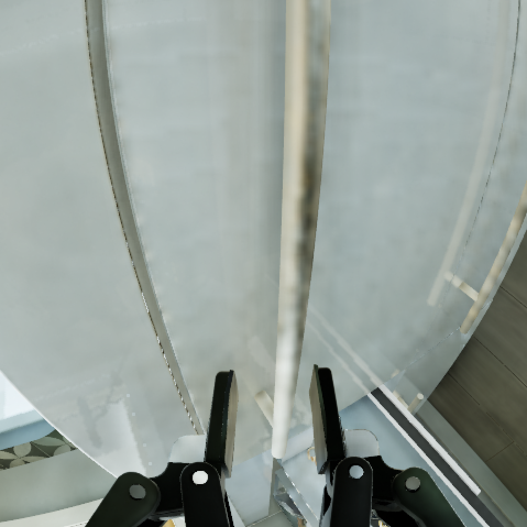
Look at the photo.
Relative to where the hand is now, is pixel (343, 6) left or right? Right.
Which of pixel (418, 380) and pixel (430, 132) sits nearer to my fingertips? Pixel (430, 132).
